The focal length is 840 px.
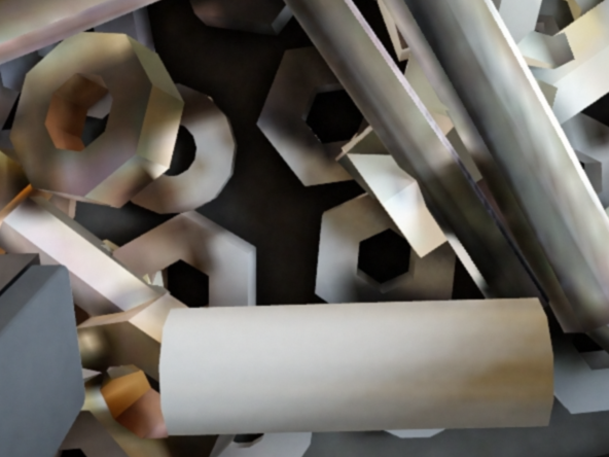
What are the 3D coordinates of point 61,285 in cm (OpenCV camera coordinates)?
(-2.1, 0.5, 7.4)

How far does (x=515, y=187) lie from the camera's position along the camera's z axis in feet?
0.284

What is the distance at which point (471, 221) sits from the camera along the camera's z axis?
0.288 feet

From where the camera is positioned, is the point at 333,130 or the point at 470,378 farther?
the point at 333,130

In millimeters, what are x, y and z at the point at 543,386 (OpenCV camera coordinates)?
(21, 14, 73)

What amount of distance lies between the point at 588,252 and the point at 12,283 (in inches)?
2.21

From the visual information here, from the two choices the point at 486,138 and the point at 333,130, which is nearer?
the point at 486,138

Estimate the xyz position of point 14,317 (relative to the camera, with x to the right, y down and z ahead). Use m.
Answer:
(-0.022, 0.007, 0.065)

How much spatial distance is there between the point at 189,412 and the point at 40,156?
35mm

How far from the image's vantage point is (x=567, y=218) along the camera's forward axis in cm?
8.6

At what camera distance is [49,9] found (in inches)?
3.35

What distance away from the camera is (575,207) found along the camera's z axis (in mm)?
86

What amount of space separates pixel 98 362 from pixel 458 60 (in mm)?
53

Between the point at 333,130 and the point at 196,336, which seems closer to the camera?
the point at 196,336

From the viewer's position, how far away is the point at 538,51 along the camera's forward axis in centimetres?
9.2

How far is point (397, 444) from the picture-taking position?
0.358 ft

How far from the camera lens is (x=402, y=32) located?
8.7 cm

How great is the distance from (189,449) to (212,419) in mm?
23

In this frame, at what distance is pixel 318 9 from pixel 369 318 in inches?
1.25

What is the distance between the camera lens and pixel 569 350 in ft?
0.321

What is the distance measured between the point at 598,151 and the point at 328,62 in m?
0.034
